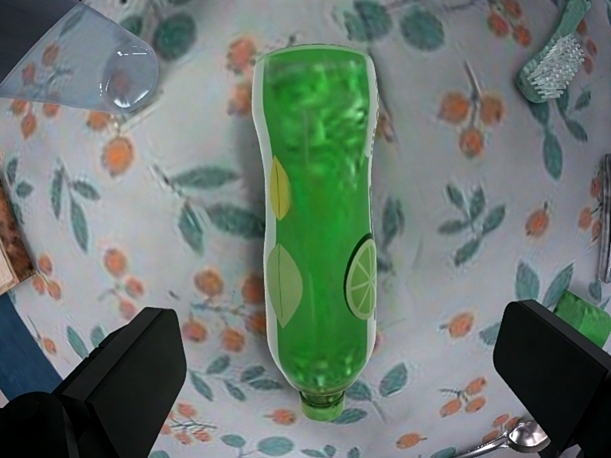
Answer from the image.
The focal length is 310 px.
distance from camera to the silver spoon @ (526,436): 23 centimetres
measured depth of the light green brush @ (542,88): 17 centimetres
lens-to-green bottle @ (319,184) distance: 13 centimetres
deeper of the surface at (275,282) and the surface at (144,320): the surface at (275,282)
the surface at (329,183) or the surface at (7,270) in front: the surface at (329,183)
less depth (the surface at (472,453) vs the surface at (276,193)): the surface at (276,193)
